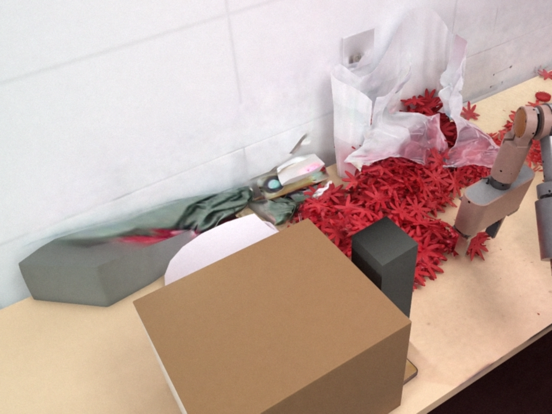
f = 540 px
Between the brown carton at (x=221, y=358) and the surface at (x=419, y=95), which is at greater depth?
Answer:
The surface at (x=419, y=95) is farther.
Between the surface at (x=531, y=345) and the large translucent plastic bag at (x=409, y=51), which is at greater depth?
Answer:
The surface at (x=531, y=345) is farther.
Between the surface at (x=204, y=411) and the small green cloth at (x=278, y=215), which is at greater depth?
Answer:
The small green cloth at (x=278, y=215) is farther.
